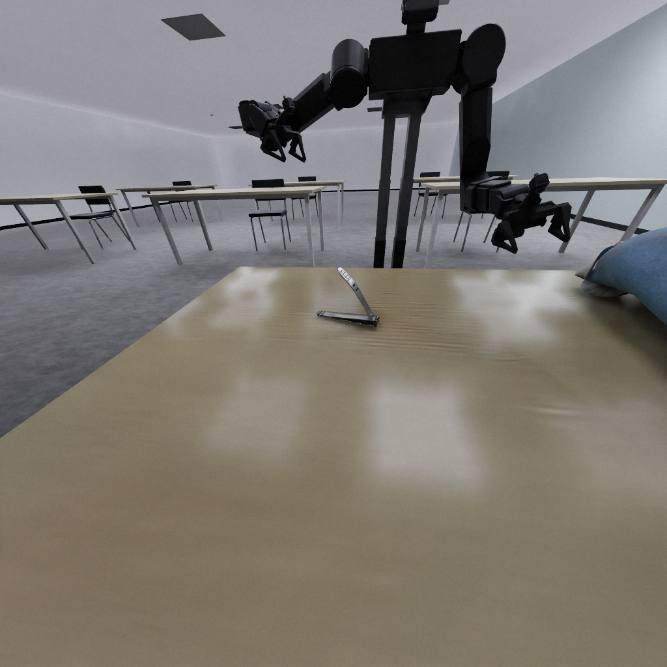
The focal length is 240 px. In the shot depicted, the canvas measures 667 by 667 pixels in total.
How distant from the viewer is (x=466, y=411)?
141 millimetres

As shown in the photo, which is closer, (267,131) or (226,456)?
(226,456)

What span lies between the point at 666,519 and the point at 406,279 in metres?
0.266

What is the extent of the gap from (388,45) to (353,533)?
1.137m

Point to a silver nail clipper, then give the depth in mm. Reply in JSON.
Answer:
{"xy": [361, 318], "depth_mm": 221}

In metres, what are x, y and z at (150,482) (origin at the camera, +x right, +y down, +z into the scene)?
(-0.088, 0.072, 0.113)

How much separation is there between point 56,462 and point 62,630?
0.257ft

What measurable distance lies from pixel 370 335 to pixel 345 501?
5.17 inches

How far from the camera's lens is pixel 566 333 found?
0.203m

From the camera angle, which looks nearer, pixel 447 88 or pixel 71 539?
pixel 71 539

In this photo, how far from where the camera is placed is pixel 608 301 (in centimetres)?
24.8

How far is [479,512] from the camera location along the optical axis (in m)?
0.099

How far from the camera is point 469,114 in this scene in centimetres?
76.8

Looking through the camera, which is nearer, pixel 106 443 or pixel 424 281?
pixel 106 443

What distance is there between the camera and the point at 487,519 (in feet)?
0.319

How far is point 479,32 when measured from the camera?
26.40 inches

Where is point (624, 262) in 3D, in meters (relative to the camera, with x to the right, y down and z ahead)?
(0.248, -0.061, 0.200)

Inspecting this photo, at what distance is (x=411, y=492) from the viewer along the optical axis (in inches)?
4.19
